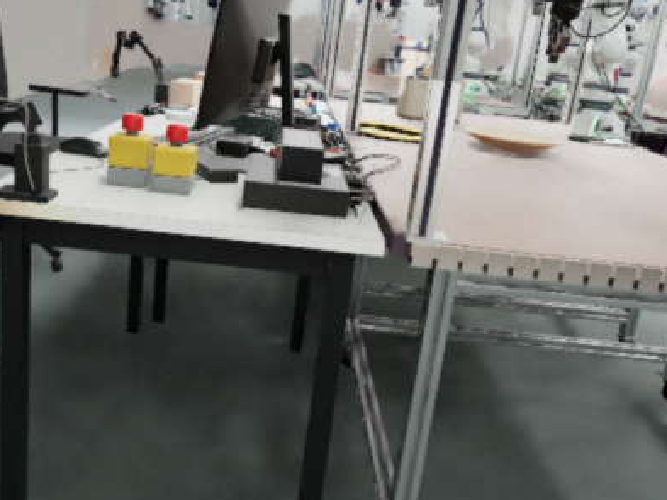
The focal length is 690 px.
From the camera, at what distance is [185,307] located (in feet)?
8.429

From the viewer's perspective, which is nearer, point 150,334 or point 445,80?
point 445,80

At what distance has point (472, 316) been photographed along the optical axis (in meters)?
2.896

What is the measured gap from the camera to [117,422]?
1798mm

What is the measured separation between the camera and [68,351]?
6.948 feet

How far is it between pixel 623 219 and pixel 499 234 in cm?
39.2

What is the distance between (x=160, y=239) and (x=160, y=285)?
1.272 metres

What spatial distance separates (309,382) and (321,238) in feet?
3.752

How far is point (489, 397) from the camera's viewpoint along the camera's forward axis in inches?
88.40

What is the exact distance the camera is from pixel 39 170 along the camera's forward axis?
1060 mm

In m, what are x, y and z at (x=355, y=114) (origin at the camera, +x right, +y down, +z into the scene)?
(0.068, -0.434, 2.183)

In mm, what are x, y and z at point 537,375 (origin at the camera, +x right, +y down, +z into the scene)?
(688, 424, 2448)

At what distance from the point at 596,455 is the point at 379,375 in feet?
2.143

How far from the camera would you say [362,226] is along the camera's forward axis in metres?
1.187

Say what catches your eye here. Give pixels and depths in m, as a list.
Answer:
- round beige plate (498,143): 2.197 m
- monitor (248,19): 1.407 m
- emergency stop button (126,156): 1.216 m
- small black box (304,156): 1.194 m

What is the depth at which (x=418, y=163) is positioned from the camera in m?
1.088

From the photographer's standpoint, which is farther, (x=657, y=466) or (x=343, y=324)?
(x=657, y=466)

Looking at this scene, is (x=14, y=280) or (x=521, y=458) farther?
(x=521, y=458)
